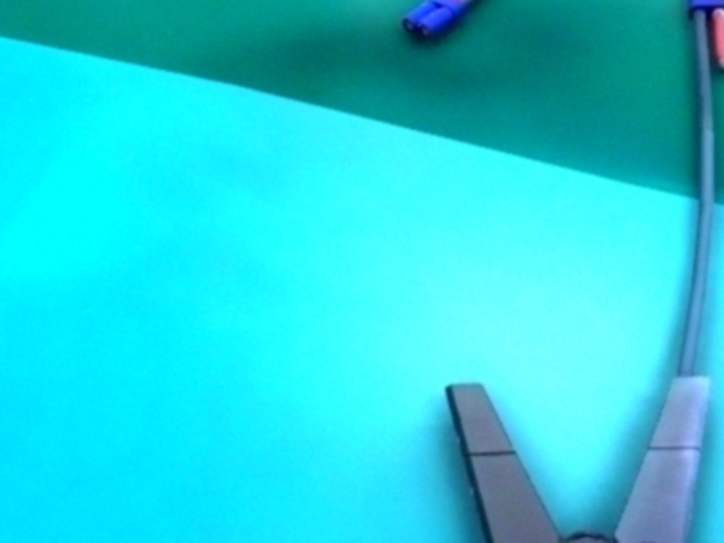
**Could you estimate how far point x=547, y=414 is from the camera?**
Maybe 28.0 cm.

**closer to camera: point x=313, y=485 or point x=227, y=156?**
Point x=313, y=485, by the look of it.

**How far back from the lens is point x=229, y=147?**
39.8 cm or so.

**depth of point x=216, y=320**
Depth: 33.5 cm.

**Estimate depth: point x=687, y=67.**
Around 37.9 cm.

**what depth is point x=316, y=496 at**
Looks like 27.8 cm.

